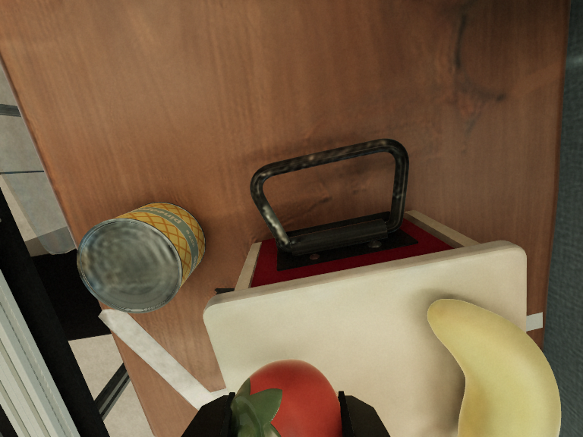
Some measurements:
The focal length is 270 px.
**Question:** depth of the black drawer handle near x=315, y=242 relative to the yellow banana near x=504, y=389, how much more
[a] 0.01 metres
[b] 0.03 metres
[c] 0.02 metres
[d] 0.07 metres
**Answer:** [d] 0.07 metres

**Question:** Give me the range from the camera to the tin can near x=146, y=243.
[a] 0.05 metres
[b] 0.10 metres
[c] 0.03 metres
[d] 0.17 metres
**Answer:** [d] 0.17 metres

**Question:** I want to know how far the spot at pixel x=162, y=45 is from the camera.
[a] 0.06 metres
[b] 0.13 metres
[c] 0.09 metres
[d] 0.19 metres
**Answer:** [d] 0.19 metres

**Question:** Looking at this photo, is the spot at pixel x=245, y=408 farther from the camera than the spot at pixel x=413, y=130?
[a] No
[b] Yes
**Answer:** [a] No

